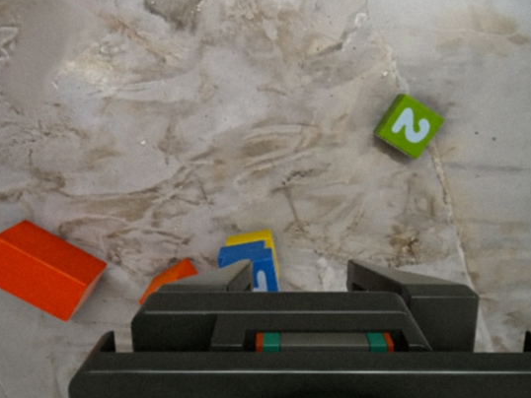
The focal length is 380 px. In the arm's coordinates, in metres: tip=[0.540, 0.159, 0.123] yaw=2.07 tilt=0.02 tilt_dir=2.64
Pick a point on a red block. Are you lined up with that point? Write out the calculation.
Red block: at (46, 261)
Where the gripper would land: (289, 220)
Offset right in the image ≈ -0.142 m
Offset up in the image ≈ -0.014 m
Image right, in the arm's axes = (cos(yaw), sin(yaw)) = (cos(2.07), sin(2.07)) = (-0.479, 0.878)
Image up, in the arm's axes = (-sin(yaw), cos(yaw)) = (-0.878, -0.479)
Move = offset right × image right + offset up × image up = -0.142 × (-0.479, 0.878) + (-0.014) × (-0.878, -0.479) = (0.080, -0.118) m
New position = tip + move = (0.540, 0.159) + (0.080, -0.118) = (0.620, 0.041) m
Length of the move = √(0.080² + (-0.118)²) = 0.143 m
Lined up (within 0.02 m)? 0.143 ≥ 0.02, so no
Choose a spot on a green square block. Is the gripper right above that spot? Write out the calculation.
Green square block: at (403, 131)
Where the gripper would land: (289, 220)
Offset right in the image ≈ 0.065 m
Offset up in the image ≈ 0.059 m
Image right, in the arm's axes = (cos(yaw), sin(yaw)) = (cos(2.07), sin(2.07)) = (-0.479, 0.878)
Image up, in the arm's axes = (-sin(yaw), cos(yaw)) = (-0.878, -0.479)
Move = offset right × image right + offset up × image up = 0.065 × (-0.479, 0.878) + 0.059 × (-0.878, -0.479) = (-0.083, 0.029) m
New position = tip + move = (0.540, 0.159) + (-0.083, 0.029) = (0.457, 0.188) m
Length of the move = √((-0.083)² + 0.029²) = 0.088 m
Lined up (within 0.02 m)? 0.088 ≥ 0.02, so no
